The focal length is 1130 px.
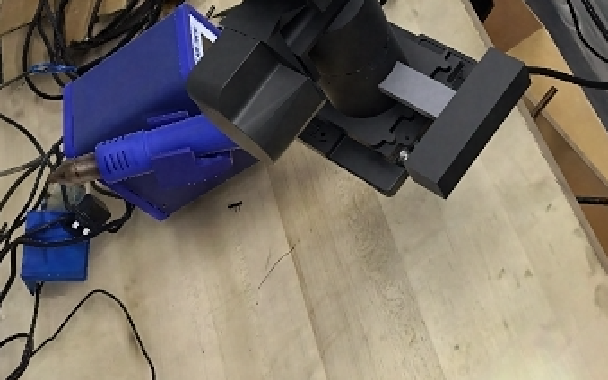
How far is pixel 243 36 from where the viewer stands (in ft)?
2.088

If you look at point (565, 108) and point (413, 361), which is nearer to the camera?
point (413, 361)

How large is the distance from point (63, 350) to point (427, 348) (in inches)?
16.36

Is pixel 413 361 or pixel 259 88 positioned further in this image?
pixel 413 361

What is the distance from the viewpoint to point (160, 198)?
3.506ft

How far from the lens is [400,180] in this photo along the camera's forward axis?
2.412ft

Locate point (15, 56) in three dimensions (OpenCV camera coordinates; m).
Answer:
(-0.360, -0.167, 1.388)

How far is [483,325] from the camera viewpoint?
829mm

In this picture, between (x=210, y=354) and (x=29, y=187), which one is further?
(x=29, y=187)

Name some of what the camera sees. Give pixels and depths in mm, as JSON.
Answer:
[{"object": "blue hot air gun", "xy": [130, 153], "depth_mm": 950}]

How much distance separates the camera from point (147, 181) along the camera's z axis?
1.048 m

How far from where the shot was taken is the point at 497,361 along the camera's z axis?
0.808 meters

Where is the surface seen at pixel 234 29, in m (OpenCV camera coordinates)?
(-0.040, -0.092, 0.643)

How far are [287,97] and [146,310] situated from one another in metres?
0.469

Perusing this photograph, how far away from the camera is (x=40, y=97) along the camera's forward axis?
4.433ft

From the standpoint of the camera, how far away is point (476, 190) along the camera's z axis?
890mm

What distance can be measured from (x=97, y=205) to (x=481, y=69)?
56.0 centimetres

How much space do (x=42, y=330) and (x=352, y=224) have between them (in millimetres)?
375
